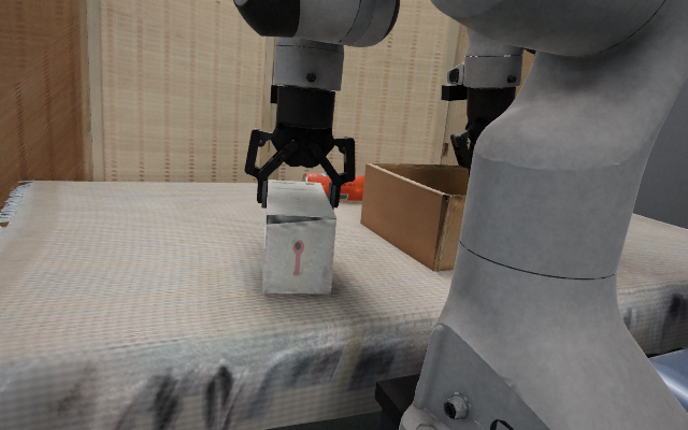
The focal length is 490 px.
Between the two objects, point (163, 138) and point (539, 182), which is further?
point (163, 138)

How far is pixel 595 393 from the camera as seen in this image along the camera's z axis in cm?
28.8

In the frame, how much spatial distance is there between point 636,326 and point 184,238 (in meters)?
0.710

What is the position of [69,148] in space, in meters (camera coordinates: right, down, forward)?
(-0.589, -0.142, 1.052)

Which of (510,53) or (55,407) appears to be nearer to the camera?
(55,407)

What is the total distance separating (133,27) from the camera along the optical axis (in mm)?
1072

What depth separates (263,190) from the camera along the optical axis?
651mm

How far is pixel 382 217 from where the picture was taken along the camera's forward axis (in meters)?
0.858

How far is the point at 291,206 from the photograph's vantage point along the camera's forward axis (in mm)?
613

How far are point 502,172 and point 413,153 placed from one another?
113.9cm

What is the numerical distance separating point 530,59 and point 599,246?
1567 millimetres

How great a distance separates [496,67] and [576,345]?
537 millimetres

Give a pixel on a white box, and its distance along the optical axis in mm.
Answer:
(298, 259), 592 mm

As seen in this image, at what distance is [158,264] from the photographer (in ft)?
2.139

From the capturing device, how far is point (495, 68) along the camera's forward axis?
74.0 cm

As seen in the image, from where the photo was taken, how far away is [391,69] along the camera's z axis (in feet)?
4.524

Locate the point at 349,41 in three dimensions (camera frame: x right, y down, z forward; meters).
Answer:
(0.006, -0.190, 0.537)

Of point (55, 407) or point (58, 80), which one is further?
point (58, 80)
